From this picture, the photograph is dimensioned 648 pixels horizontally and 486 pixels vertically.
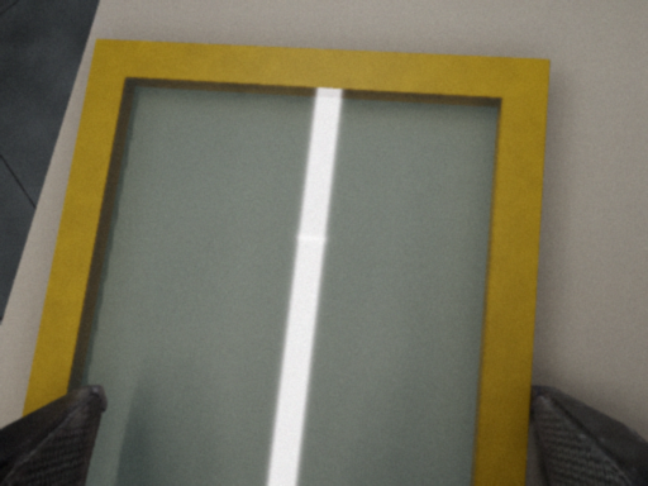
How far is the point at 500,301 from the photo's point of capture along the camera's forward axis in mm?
104

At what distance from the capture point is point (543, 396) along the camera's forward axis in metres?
0.098

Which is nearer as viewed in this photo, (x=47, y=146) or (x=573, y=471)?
(x=573, y=471)

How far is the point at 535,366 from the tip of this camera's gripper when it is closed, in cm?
4.3

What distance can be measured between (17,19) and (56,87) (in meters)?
0.170

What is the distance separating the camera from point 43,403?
0.369ft

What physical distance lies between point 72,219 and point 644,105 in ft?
0.403

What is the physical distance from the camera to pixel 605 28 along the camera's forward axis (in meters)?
0.116

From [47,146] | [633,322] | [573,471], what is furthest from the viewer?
[47,146]

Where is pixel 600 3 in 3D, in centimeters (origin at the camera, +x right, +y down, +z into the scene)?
(5.9, -5.2, 11.8)

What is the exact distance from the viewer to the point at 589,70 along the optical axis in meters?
0.115

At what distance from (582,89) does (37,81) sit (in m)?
1.092

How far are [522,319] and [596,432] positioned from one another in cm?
2.6

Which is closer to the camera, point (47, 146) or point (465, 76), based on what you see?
point (465, 76)

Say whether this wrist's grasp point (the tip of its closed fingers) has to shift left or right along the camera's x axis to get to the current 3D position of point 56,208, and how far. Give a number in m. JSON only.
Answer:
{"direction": "left", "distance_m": 0.060}

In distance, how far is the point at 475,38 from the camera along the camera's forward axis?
120mm

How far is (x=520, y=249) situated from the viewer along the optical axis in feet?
0.346

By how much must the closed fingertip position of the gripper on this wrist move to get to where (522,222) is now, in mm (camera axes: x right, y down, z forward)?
(40, -32, 4)

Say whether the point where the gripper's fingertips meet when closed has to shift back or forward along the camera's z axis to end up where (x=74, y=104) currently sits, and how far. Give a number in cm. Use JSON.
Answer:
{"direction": "forward", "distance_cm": 2.7}

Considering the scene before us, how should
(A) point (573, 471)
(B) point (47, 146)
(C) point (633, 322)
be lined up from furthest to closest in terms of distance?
(B) point (47, 146)
(C) point (633, 322)
(A) point (573, 471)

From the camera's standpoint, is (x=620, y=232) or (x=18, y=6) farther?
(x=18, y=6)

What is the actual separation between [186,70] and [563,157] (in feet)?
0.272

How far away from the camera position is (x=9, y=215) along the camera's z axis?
3.160ft

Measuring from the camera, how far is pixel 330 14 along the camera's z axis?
12.5cm

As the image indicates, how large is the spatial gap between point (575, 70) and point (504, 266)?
0.152ft

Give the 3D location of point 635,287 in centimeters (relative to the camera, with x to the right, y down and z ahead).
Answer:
(6.1, 0.9, 10.7)

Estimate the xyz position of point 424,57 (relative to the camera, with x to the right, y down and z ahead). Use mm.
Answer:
(21, -39, 114)
